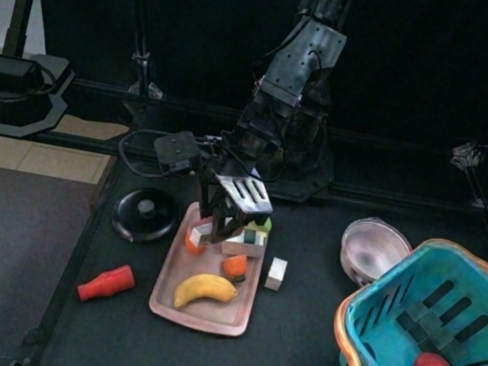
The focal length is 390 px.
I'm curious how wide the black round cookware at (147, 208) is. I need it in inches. 4.5 in, roughly.
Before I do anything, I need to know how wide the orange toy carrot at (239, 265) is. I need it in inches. Close to 1.4 in.
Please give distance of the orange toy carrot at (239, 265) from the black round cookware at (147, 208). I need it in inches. Around 7.3 in, point to point.
